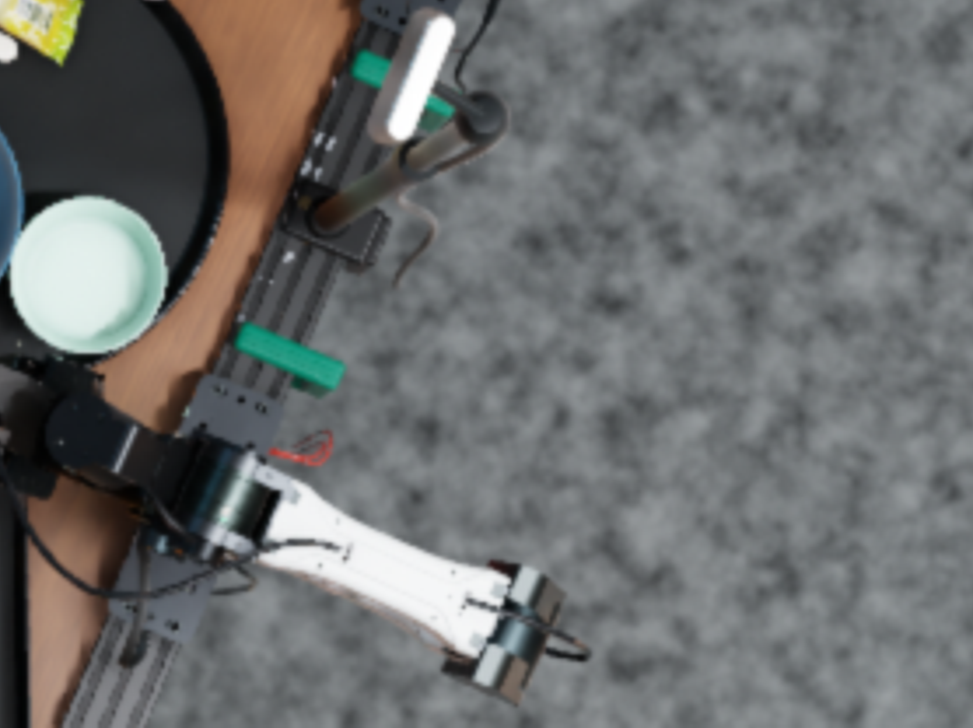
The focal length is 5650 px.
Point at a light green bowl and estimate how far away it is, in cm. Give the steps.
Position in the image: (110, 299)
Opposite edges: (87, 196), (87, 353)
Apparent size = 353 - 196 = 157 px
True size ≈ 12.1 cm
Depth = focal length · true size / apparent size = 5650 · 12.1 / 157 = 435.4 cm
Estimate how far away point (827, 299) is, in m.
5.171
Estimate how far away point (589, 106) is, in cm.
517.7
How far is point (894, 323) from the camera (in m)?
5.173
